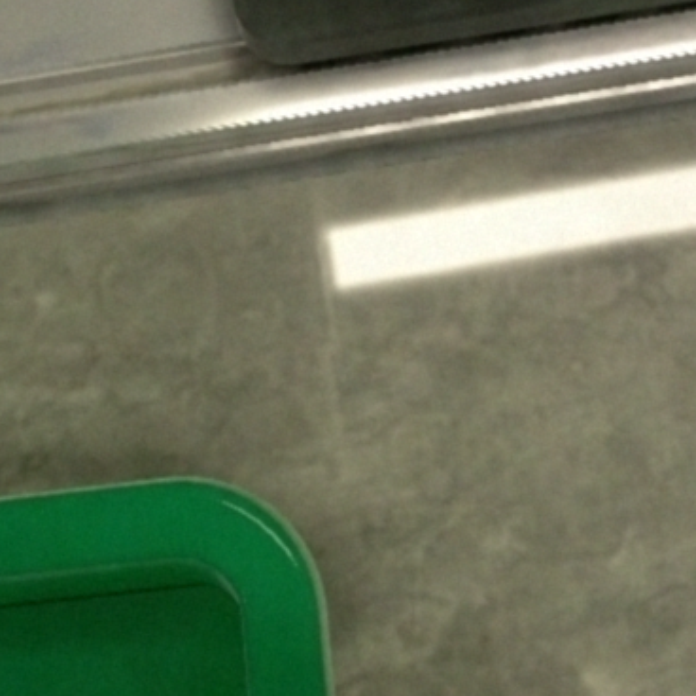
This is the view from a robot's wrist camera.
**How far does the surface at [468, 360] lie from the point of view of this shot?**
approximately 25.3 cm

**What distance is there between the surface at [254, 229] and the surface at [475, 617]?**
approximately 8.5 cm

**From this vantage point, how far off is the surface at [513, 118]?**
approximately 28.2 cm

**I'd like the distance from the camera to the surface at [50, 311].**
approximately 25.6 cm

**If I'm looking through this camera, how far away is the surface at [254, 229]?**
approximately 25.7 cm

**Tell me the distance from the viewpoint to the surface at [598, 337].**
approximately 25.4 cm

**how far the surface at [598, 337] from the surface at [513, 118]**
approximately 5.7 cm

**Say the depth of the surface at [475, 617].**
approximately 24.7 cm

